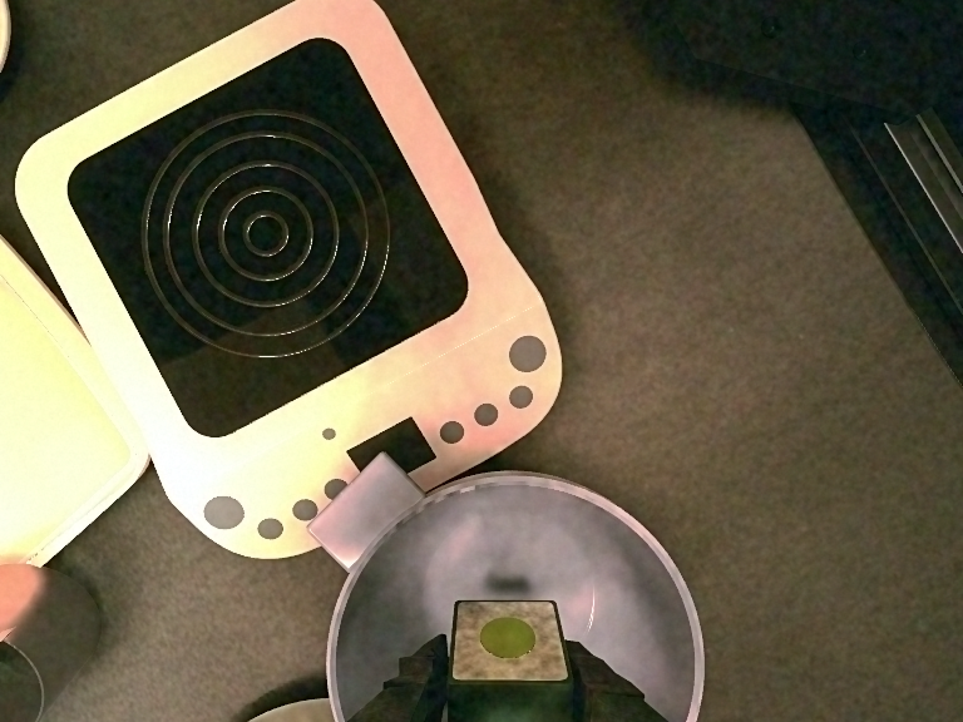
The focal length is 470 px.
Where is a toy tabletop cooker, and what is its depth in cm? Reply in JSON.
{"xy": [342, 334], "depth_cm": 16.9}
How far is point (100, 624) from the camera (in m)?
0.20
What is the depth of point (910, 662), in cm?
20.1
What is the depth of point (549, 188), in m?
0.20
